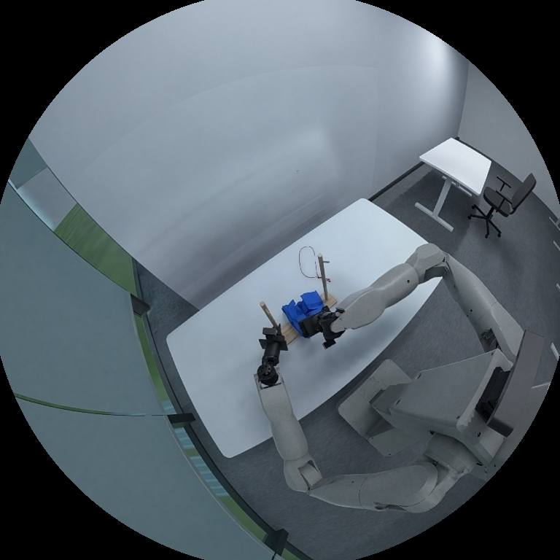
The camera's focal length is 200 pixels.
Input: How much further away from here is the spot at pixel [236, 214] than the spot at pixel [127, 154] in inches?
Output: approximately 25.7 inches
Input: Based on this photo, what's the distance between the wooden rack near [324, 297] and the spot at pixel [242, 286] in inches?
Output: approximately 17.7 inches
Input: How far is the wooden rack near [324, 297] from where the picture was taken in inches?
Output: approximately 37.0 inches
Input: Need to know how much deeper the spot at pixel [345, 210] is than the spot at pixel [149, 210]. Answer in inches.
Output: approximately 15.0 inches
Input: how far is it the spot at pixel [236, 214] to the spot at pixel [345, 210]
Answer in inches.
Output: approximately 28.5 inches
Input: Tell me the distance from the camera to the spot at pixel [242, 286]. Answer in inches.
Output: approximately 42.7 inches
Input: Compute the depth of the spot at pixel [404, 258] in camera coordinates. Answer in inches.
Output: approximately 38.1 inches
